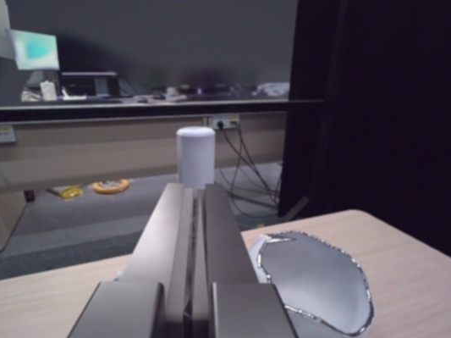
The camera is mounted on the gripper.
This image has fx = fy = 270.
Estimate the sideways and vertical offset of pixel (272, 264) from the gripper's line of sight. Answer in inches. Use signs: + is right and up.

3.7, -8.1

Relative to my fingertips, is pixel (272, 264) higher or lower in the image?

lower

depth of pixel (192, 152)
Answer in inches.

5.3

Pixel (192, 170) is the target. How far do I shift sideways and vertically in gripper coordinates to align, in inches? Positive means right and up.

-0.1, -0.5

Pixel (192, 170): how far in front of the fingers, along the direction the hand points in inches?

2.7

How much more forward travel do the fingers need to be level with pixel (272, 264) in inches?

9.2

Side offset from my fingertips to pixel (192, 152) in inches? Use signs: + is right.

-0.1

